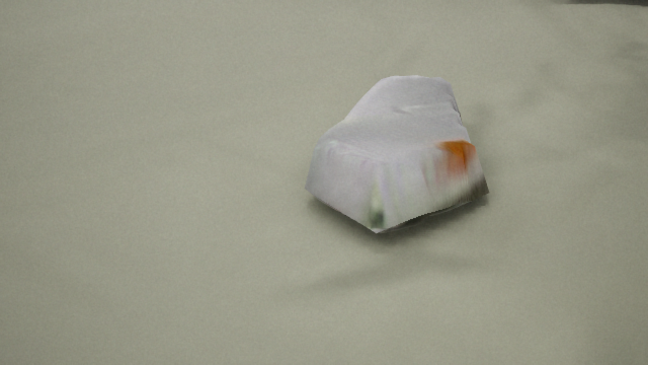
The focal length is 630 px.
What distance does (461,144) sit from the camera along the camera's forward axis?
211 mm

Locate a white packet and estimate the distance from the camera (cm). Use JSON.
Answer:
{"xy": [415, 175], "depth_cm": 19.8}

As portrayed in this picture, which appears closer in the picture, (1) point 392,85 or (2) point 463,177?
(2) point 463,177

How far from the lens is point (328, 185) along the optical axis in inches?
8.44

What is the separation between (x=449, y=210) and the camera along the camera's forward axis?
0.703 feet

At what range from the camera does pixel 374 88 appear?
0.26 m

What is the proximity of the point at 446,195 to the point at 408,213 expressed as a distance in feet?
0.05

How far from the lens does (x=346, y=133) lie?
0.22 metres

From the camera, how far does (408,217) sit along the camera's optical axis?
20.0 cm

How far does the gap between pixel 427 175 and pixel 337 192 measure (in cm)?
3.1

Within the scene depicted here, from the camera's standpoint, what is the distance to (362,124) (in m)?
0.23

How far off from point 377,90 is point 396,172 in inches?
2.81

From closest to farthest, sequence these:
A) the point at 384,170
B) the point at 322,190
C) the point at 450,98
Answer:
the point at 384,170
the point at 322,190
the point at 450,98

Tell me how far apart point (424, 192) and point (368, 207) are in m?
0.02

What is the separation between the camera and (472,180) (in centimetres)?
21.3

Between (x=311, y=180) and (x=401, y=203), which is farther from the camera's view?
(x=311, y=180)

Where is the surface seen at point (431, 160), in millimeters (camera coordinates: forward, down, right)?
(203, -7, 35)

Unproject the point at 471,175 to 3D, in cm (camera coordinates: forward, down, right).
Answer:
(21.3, -0.2, 5.0)
